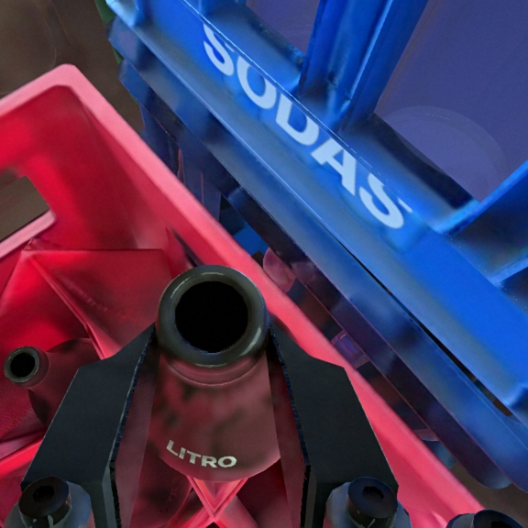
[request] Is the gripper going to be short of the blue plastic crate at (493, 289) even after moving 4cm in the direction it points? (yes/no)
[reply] Yes
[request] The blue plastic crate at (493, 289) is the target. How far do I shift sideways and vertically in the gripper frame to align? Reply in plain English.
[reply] It's 11.7cm to the right and 1.9cm down.
